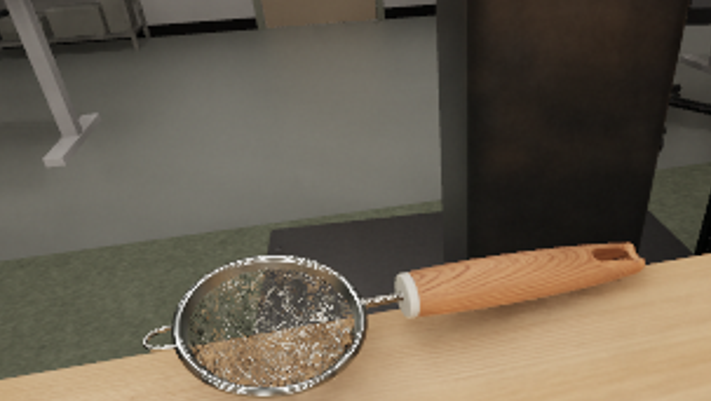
The mesh strainer at pixel x=580, y=268 is how far from the camera (cm)? Use a full sentence.
The depth of the mesh strainer at pixel x=580, y=268 is 23.4 cm.

Can you tell how far pixel x=665, y=200 is from the camera (cm)? Use a full sentence.
From where the picture was taken, pixel x=665, y=200 is about 163.2 cm away.

What's the range from the camera to pixel x=655, y=317 (cm)? Use a full sentence.
Relative to the camera, pixel x=655, y=317 sits at a depth of 22.1 cm.

Quick one: depth of pixel x=470, y=120 (cm)? Use a full sentence.
In this image, the depth of pixel x=470, y=120 is roughly 36.1 cm.

Which sits in front relative to the camera, pixel x=529, y=10 or pixel x=472, y=186? Use a full sentence.
The nearer to the camera, of pixel x=529, y=10 and pixel x=472, y=186, is pixel x=529, y=10.

So how far away from us is pixel x=651, y=50 in this picture (cm)? Use a full sentence.
Relative to the camera, pixel x=651, y=50 sits at a depth of 33.3 cm.

What's the z-distance of pixel x=519, y=277 from the camera (cm)? Use a full sentence.
Along the camera's viewing axis, pixel x=519, y=277 is 22.5 cm out.

